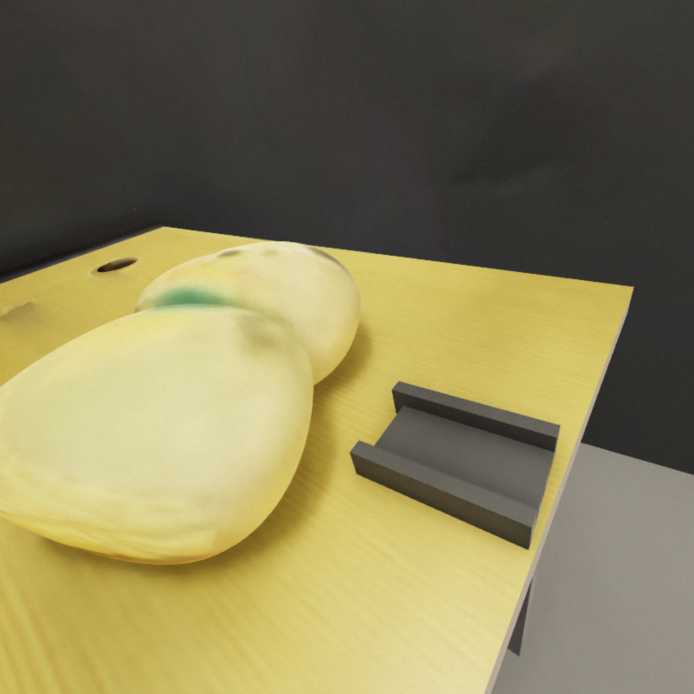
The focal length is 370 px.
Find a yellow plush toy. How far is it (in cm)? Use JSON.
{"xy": [96, 428], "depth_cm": 11.5}
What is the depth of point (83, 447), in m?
0.11
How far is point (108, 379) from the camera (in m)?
0.13
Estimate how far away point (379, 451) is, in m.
0.17
